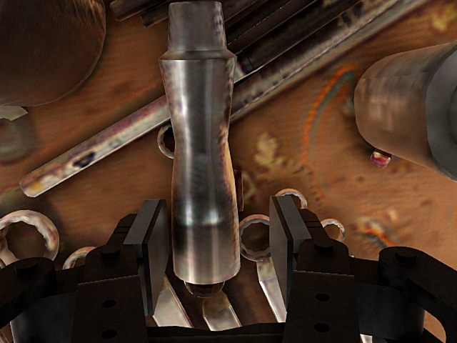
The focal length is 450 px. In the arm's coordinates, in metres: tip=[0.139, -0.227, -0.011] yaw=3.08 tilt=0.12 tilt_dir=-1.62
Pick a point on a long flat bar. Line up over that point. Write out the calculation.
Long flat bar: at (106, 140)
Where the gripper would land: (218, 214)
Error right in the picture: about -0.039 m
Error up in the picture: about 0.030 m
Picture right, in the arm's axes = (cos(yaw), sin(yaw)) = (cos(3.08), sin(3.08)) = (-0.998, 0.062)
Picture up, in the arm's axes = (-sin(yaw), cos(yaw)) = (-0.062, -0.998)
Move = error right * picture right + error up * picture up = -0.039 * (-0.998, 0.062) + 0.030 * (-0.062, -0.998) = (0.037, -0.032) m
Target = tip + move = (0.139, -0.227) + (0.037, -0.032) = (0.176, -0.259) m
Distance to move = sqrt(0.037^2 + (-0.032)^2) = 0.049 m
Lined up before moving (within 0.02 m)? 0.049 >= 0.02, so no
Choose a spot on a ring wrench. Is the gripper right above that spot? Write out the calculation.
Ring wrench: at (325, 221)
Where the gripper would land: (218, 214)
Error right in the picture: about 0.040 m
Error up in the picture: about -0.004 m
Picture right, in the arm's axes = (cos(yaw), sin(yaw)) = (cos(3.08), sin(3.08)) = (-0.998, 0.062)
Picture up, in the arm's axes = (-sin(yaw), cos(yaw)) = (-0.062, -0.998)
Move = error right * picture right + error up * picture up = 0.040 * (-0.998, 0.062) + (-0.004) * (-0.062, -0.998) = (-0.040, 0.006) m
Target = tip + move = (0.139, -0.227) + (-0.040, 0.006) = (0.099, -0.221) m
Distance to move = sqrt((-0.040)^2 + 0.006^2) = 0.040 m
Lined up (within 0.02 m)? 0.040 >= 0.02, so no
